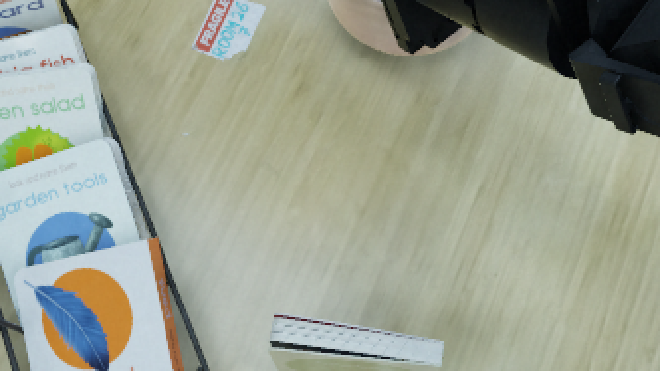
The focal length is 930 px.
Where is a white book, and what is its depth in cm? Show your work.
Pixel: (371, 348)
Opposite edges: (269, 342), (439, 370)
Apparent size = √((439 − 269)² + (370 − 342)²) = 172 px
Real size ≈ 8.9 cm
Depth = focal length × real size / apparent size = 930 × 8.9 / 172 = 48.1 cm
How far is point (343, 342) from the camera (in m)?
0.47
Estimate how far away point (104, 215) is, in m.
0.55
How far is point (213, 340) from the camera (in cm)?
56.9
